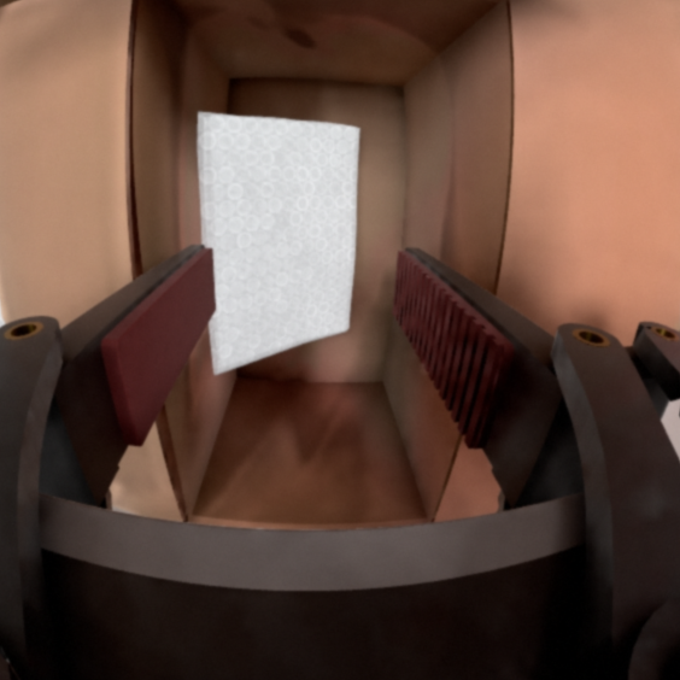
Query: Compute the depth of the spot at pixel <482, 324> in camera coordinates. [cm] Round it. Write numbers in words.
Result: Six centimetres.
Query: In this photo, does the white textured sheet at pixel <297, 183> lie less than 30 centimetres from the point the shot was taken from?
Result: Yes.
Query: Where along the depth axis is the spot at pixel <368, 100>, counting from the camera (cm)? Round it. Write numbers in words.
Result: Nineteen centimetres.
Query: I'd like the distance from the camera to the spot at pixel <514, 287>. [cm] Round it. Write numbers in words.
Result: Ten centimetres.
Query: Is the gap between the camera and the spot at pixel <46, 180> smaller than 6 centimetres?
Result: No.
